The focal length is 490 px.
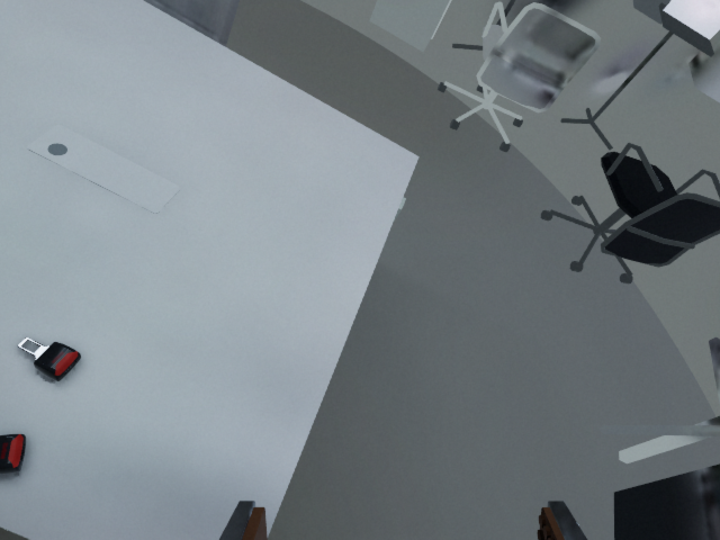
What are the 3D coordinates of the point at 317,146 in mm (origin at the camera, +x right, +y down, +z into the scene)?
(-117, -339, 1348)

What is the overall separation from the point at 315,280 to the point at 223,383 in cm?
30.6

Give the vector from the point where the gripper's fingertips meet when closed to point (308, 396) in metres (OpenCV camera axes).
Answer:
(-0.112, 0.173, 0.800)

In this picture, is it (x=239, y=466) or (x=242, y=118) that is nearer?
(x=239, y=466)

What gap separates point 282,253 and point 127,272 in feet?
1.03

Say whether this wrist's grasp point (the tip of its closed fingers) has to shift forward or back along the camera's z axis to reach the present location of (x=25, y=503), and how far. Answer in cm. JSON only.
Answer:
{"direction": "forward", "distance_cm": 57.3}

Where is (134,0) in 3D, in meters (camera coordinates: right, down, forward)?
(-0.641, -0.765, 1.418)

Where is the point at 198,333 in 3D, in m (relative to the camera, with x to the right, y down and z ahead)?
(-0.308, 0.121, 0.946)

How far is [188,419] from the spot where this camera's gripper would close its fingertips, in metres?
0.79

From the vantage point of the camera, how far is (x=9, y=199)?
0.97 m

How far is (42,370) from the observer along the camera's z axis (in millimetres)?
807

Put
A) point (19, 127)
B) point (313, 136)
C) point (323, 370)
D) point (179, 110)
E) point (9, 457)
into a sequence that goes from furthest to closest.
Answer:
1. point (313, 136)
2. point (179, 110)
3. point (19, 127)
4. point (323, 370)
5. point (9, 457)

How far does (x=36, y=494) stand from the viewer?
733 millimetres

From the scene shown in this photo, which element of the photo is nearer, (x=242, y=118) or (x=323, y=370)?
(x=323, y=370)

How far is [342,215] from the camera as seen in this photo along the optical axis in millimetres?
1240

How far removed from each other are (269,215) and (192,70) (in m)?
0.51

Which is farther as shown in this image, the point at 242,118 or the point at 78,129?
the point at 242,118

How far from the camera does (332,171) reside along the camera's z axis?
1315 millimetres

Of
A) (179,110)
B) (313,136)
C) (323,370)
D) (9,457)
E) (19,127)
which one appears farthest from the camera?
(313,136)

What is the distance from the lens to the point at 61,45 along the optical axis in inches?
48.39

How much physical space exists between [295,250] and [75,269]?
42.9 centimetres

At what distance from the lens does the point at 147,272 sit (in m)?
0.98

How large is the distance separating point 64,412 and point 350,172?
85.2 centimetres

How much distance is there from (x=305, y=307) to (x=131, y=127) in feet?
1.95

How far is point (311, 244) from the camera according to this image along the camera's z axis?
1.16 metres

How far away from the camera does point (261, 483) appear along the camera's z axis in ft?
2.75

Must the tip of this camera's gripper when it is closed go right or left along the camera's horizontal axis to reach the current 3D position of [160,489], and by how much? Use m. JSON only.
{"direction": "left", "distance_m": 0.327}
